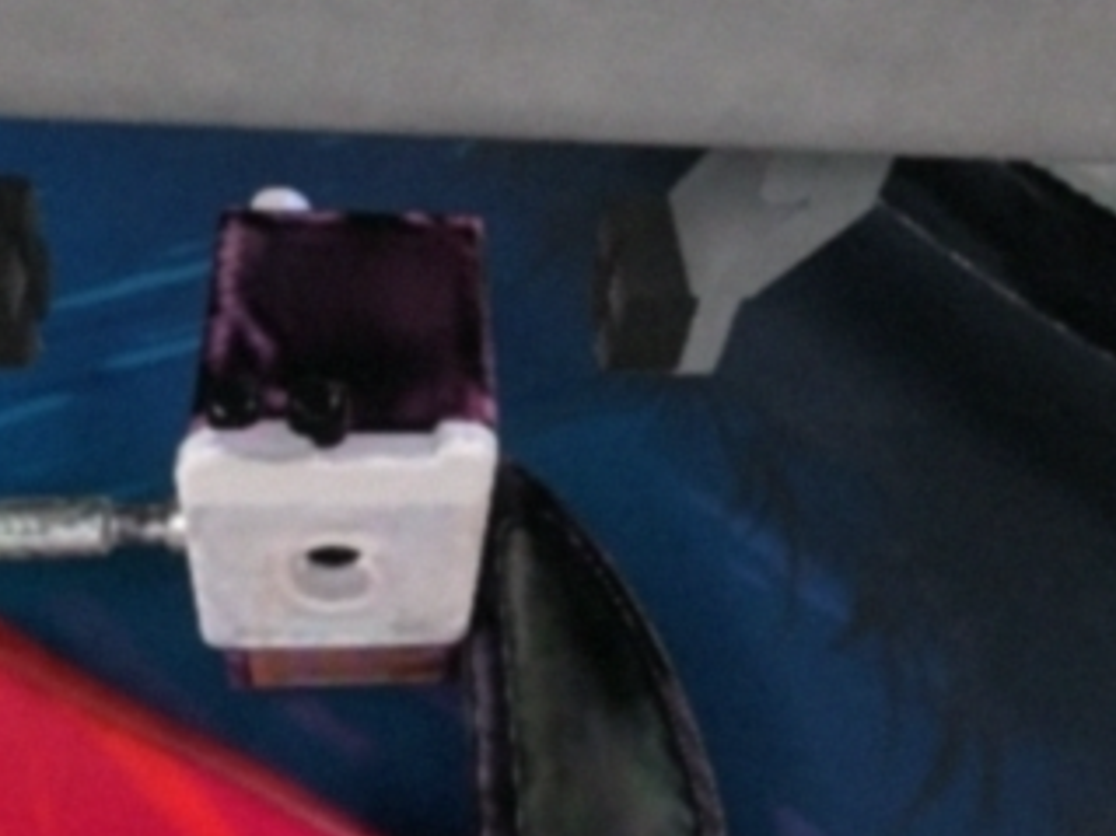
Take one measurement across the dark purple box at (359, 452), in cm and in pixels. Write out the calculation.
Physical size ≈ 4.3 cm
Edges: (189, 429), (492, 471)
Size in the image = √((492 - 189)² + (471 - 429)²) = 306 px
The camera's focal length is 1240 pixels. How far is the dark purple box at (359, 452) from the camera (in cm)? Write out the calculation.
Depth = focal length · physical size / size in the image = 1240 · 4.3 / 306 = 17.4 cm
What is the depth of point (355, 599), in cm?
20.5
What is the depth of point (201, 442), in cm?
17.1
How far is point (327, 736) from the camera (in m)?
0.233
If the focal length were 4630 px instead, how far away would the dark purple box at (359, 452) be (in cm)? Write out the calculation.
Depth = focal length · physical size / size in the image = 4630 · 4.3 / 306 = 65.1 cm
